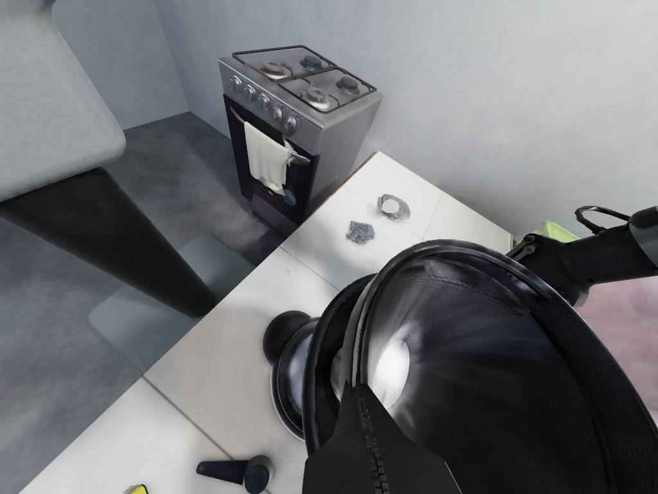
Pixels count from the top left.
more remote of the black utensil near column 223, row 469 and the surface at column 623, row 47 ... the surface at column 623, row 47
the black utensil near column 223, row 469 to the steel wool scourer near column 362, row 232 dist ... 48.9cm
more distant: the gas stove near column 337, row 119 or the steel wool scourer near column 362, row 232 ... the gas stove
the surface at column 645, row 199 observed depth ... 73.1cm
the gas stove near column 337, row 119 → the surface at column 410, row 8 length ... 52.8cm
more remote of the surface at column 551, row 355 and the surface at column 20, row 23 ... the surface at column 20, row 23
